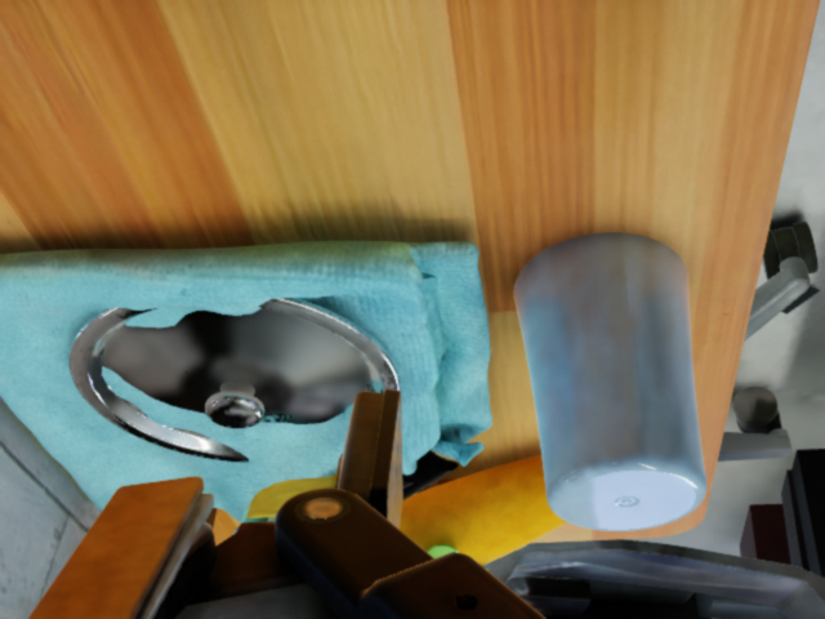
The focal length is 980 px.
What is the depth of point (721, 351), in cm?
30.5
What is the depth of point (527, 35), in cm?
20.9
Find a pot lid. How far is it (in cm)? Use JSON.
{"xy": [183, 360], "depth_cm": 28.4}
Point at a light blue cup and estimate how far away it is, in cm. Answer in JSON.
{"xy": [611, 289], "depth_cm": 25.1}
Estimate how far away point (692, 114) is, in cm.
22.7
